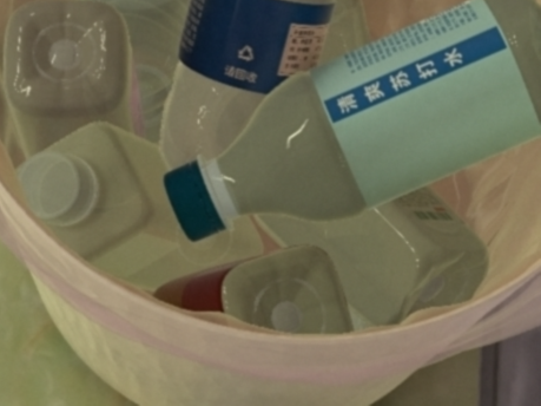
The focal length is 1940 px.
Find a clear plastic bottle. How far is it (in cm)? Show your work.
Pixel: (482, 99)
Opposite edges: (353, 50), (414, 189)
Size in pixels = sqrt((414 - 353)^2 + (189 - 50)^2) = 152 px
Physical size ≈ 6.0 cm
Distance = focal length * physical size / size in pixels = 1940 * 6.0 / 152 = 76.6 cm
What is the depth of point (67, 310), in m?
0.771
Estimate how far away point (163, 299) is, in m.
0.842
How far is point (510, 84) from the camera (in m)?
0.743
